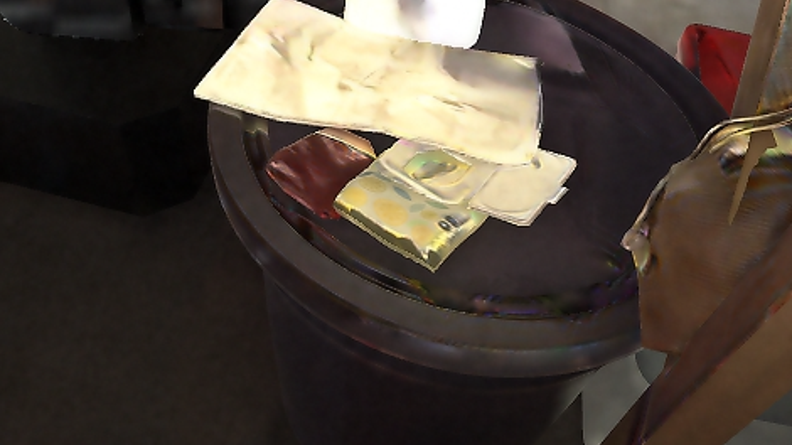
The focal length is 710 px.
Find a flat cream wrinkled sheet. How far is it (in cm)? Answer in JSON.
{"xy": [460, 95], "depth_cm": 61.7}
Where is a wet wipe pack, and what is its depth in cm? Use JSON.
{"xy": [423, 191], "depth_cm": 54.5}
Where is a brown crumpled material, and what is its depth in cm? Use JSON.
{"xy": [679, 284], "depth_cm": 48.3}
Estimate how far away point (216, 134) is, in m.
0.60
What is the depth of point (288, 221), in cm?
56.7
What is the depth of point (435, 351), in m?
0.50
